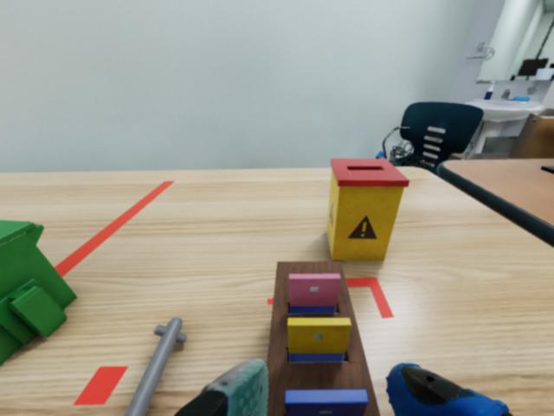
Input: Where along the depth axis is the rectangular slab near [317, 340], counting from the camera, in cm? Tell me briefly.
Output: Looks like 9.0 cm.
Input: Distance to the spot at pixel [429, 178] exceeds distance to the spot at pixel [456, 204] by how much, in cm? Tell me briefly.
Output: 8.9 cm behind.
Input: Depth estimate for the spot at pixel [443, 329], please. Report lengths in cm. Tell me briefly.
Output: 15.2 cm or so.
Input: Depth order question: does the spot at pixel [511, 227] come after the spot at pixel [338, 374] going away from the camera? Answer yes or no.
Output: Yes
